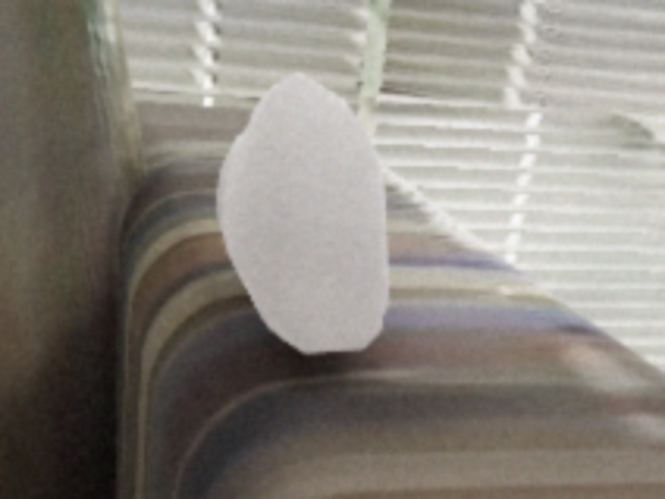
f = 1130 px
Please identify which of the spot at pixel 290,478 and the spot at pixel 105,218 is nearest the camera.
the spot at pixel 290,478
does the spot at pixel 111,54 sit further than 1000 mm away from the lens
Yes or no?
no
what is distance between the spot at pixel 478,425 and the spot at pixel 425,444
20 mm
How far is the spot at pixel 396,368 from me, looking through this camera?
301 mm
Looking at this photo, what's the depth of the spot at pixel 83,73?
502 mm
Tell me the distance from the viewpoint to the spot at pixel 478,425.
268 mm
